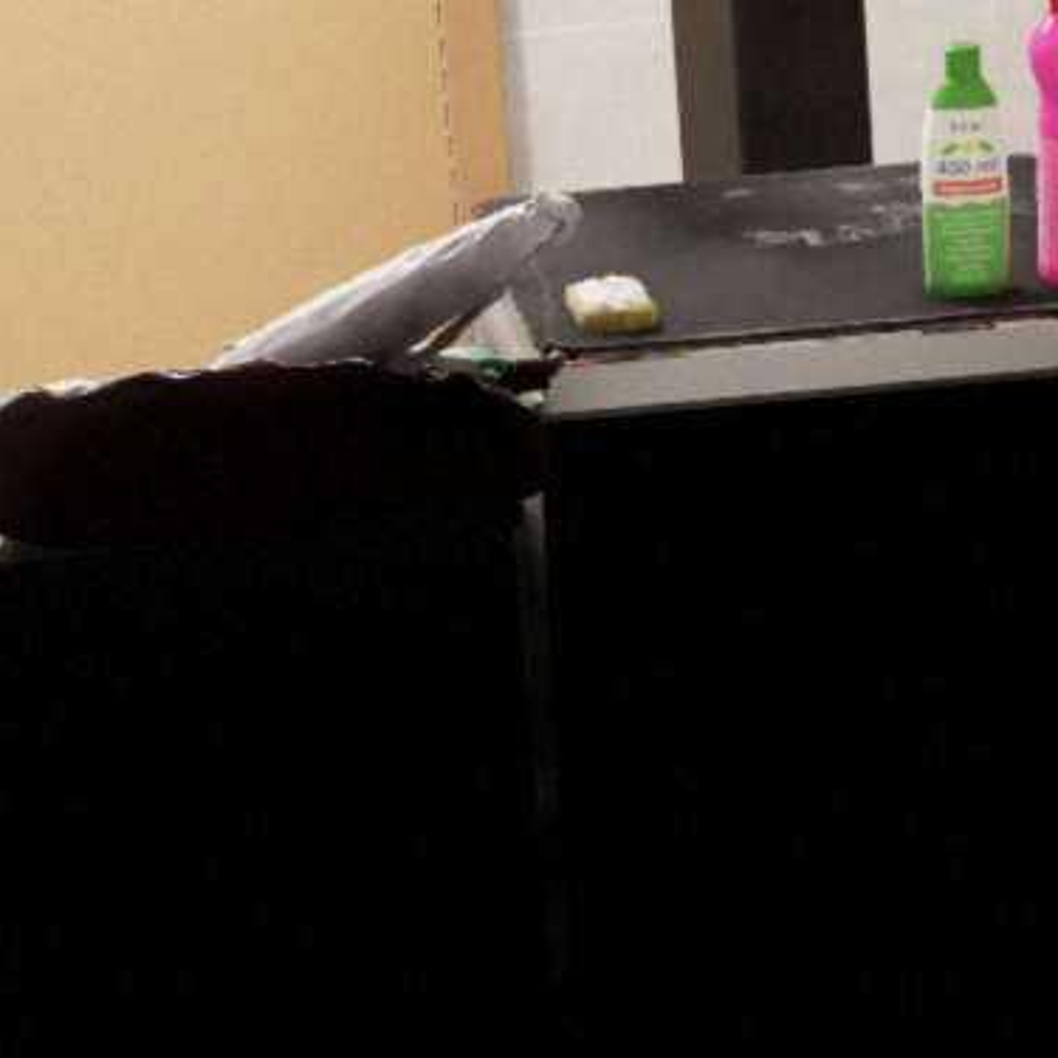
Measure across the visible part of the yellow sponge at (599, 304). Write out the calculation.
True size ≈ 7.9 cm
Edge pixels: (567, 304), (656, 304)
Apparent size = 656 - 567 = 89 px
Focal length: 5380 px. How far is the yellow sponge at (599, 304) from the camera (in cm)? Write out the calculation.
Distance from the camera = focal length × true size / apparent size = 5380 × 7.9 / 89 = 477.6 cm
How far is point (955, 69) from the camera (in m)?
4.50
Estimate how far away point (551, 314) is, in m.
4.59
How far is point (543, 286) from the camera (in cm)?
466.6
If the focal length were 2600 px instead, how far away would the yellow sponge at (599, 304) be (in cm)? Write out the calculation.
Distance from the camera = focal length × true size / apparent size = 2600 × 7.9 / 89 = 230.8 cm
